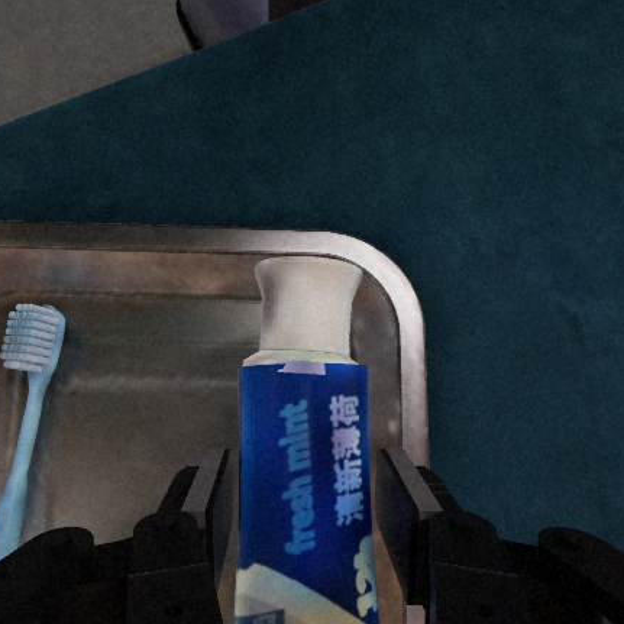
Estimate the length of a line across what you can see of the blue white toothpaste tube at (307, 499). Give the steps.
Real size ≈ 3.5 cm
Opposite edges: (238, 498), (370, 501)
Apparent size = √((370 - 238)² + (501 - 498)²) = 132 px
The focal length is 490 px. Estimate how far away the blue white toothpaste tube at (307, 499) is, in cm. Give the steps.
Depth = focal length × real size / apparent size = 490 × 3.5 / 132 = 13.0 cm
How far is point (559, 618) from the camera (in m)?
0.085
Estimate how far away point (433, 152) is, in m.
0.201
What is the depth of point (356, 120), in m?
0.202
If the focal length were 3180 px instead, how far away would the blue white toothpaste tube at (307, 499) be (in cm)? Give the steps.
Depth = focal length × real size / apparent size = 3180 × 3.5 / 132 = 84.3 cm
